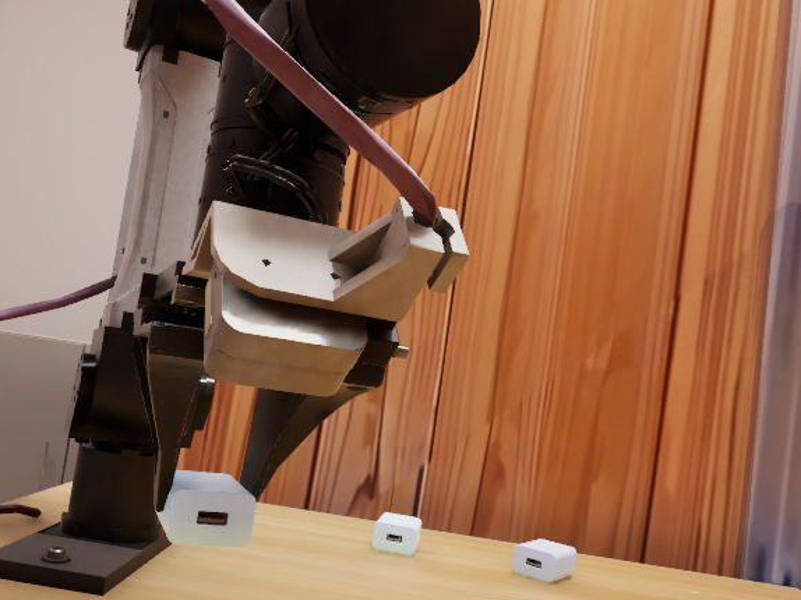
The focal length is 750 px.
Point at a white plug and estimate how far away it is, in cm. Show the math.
Position in the image: (214, 519)
Endpoints: (164, 505), (255, 513)
Span in the image = √((255 - 164)² + (513 - 505)²) = 91 px
True span ≈ 3.8 cm
Depth = focal length × true span / span in the image = 750 × 3.8 / 91 = 31.3 cm
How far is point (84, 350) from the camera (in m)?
2.125
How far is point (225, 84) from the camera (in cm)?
29.4
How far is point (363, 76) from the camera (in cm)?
21.8
